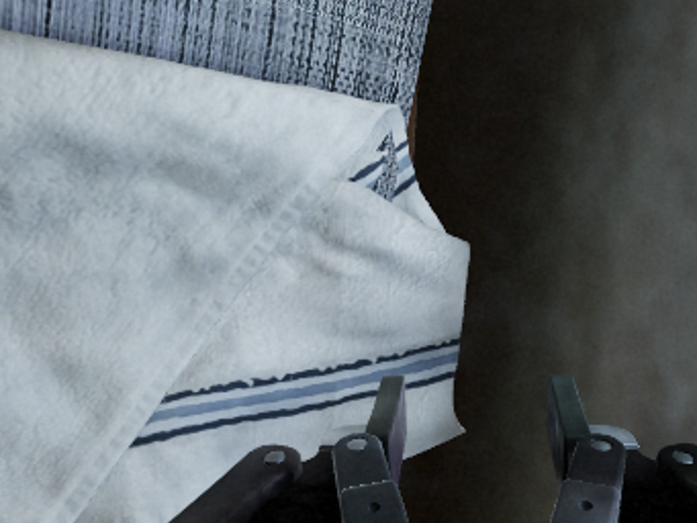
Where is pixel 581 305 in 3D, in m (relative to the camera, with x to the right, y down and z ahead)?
(0.100, 0.019, 0.250)

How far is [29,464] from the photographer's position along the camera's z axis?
0.222 metres

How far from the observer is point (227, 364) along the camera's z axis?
0.736 ft

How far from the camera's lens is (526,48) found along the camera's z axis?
0.308 metres

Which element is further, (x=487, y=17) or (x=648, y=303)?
(x=487, y=17)

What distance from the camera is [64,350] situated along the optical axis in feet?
0.704

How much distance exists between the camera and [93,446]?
0.734 feet

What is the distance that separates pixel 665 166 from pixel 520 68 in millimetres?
137

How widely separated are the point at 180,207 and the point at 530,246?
0.556 feet

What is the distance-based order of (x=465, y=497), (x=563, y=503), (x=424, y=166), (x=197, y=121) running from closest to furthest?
(x=563, y=503) < (x=197, y=121) < (x=465, y=497) < (x=424, y=166)

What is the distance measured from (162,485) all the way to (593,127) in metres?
0.215

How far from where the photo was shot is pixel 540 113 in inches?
11.44

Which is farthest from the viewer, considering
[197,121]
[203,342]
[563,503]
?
[203,342]

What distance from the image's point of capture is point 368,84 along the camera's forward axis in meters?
0.210

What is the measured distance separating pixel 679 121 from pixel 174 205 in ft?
0.546

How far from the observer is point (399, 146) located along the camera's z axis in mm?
216

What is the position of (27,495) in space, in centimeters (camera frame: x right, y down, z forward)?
(-10.3, 7.8, 22.4)

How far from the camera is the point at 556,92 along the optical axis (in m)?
0.275

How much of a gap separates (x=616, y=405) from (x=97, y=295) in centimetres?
18.6

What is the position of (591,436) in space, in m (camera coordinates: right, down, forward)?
(0.059, 0.043, 0.141)

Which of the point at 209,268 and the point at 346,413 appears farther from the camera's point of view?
the point at 346,413

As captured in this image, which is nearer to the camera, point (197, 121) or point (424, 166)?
point (197, 121)

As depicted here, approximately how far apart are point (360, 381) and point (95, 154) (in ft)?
0.377
